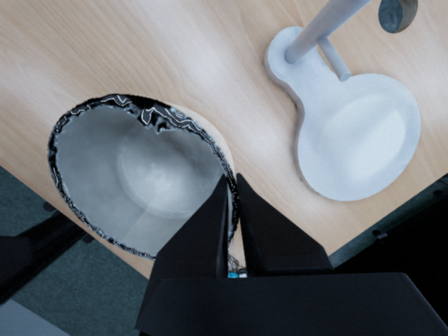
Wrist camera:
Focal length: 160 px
estimated depth of the white peg stand seen at (330,141) (mm) = 218
the white peg stand seen at (330,141) left or right of hand = right
